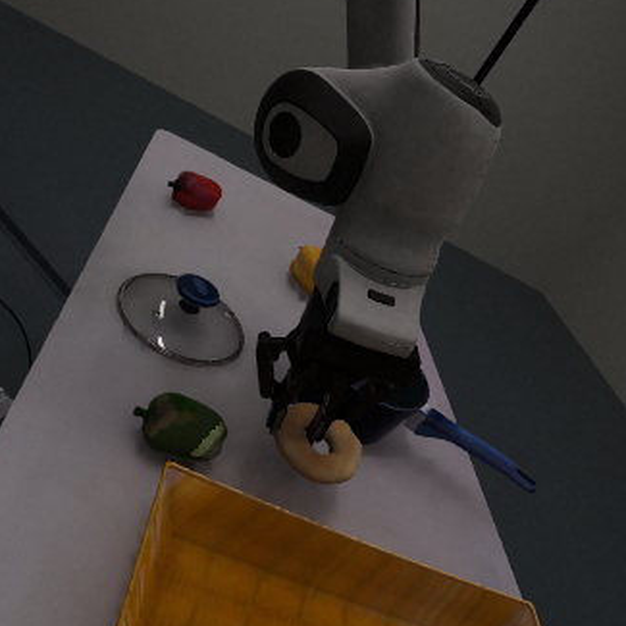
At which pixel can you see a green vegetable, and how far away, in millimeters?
(178, 426), 514 millimeters

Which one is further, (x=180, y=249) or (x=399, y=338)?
(x=180, y=249)

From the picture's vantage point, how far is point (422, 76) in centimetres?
38.0

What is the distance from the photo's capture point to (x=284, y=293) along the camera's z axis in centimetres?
92.5

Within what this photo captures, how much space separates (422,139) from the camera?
0.384 meters

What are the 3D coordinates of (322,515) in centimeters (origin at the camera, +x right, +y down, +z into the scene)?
(1.0, 21.2, 59.3)

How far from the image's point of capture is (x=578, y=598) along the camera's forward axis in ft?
6.543

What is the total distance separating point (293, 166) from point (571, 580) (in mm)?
2155

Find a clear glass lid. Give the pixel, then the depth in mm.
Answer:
[156, 313], 680 mm

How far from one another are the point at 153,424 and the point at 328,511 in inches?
8.45

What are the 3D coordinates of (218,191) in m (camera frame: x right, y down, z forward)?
(-0.161, -0.205, 0.976)

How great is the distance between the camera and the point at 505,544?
201.2 centimetres

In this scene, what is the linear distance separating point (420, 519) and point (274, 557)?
0.237 metres

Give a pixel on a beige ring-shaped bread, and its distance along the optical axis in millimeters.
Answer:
(338, 461), 553 millimeters

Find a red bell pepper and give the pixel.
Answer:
(197, 199)

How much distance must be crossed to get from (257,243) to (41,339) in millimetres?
915

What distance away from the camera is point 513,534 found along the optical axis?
208.1cm

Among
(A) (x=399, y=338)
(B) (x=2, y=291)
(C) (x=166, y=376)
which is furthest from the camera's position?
(B) (x=2, y=291)

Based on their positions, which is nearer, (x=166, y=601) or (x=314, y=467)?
(x=166, y=601)

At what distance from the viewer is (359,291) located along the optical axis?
41.8 cm

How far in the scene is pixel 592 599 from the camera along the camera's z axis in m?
2.027
